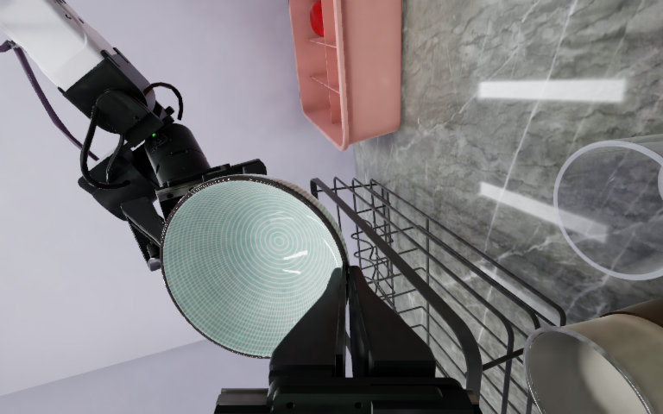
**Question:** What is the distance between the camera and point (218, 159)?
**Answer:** About 69.6 centimetres.

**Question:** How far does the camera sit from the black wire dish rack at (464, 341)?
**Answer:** 22.5 centimetres or so.

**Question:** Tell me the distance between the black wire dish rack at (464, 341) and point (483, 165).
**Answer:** About 18.6 centimetres apart.

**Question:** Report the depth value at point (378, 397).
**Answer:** That's 10.8 centimetres.

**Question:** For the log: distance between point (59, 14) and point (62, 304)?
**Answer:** Somewhere around 56.0 centimetres.

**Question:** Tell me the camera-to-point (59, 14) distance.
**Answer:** 33.2 centimetres.

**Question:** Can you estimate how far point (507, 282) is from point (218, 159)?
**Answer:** The distance is about 53.6 centimetres.

